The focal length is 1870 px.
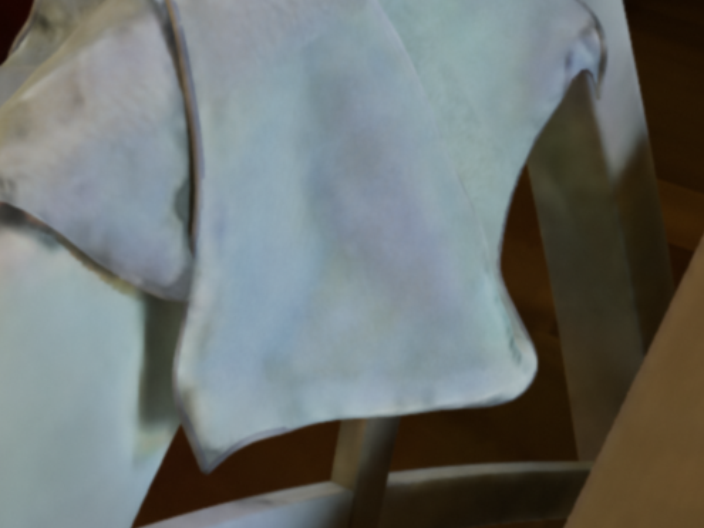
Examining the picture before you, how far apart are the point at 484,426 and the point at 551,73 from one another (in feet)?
2.853

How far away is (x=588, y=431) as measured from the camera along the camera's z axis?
0.832m

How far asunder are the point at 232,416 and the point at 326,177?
7.1cm

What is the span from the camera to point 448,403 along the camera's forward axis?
55.4cm

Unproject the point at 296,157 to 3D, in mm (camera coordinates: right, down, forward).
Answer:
(-15, -29, 505)

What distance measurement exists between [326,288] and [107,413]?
0.075 m

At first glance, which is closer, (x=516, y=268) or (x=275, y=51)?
(x=275, y=51)

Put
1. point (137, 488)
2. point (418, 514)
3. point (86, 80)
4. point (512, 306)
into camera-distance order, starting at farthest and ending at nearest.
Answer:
point (418, 514)
point (512, 306)
point (137, 488)
point (86, 80)

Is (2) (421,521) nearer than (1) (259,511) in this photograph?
No

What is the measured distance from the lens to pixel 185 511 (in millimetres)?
1448

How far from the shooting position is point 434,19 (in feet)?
1.864

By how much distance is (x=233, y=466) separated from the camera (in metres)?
1.472

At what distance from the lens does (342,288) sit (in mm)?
524

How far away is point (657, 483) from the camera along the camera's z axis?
0.589 metres

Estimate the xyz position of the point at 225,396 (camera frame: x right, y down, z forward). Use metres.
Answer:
(-0.034, 0.035, 0.497)

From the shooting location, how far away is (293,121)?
0.499 m

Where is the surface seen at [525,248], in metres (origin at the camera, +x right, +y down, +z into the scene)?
(0.148, -0.013, 1.595)

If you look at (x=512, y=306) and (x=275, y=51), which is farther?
(x=512, y=306)

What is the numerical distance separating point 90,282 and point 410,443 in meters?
1.022

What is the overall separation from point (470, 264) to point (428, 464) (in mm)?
940

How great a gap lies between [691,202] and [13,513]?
1.236m

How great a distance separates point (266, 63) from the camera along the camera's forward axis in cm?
48.7

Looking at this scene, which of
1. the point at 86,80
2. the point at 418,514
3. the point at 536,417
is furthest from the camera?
the point at 536,417
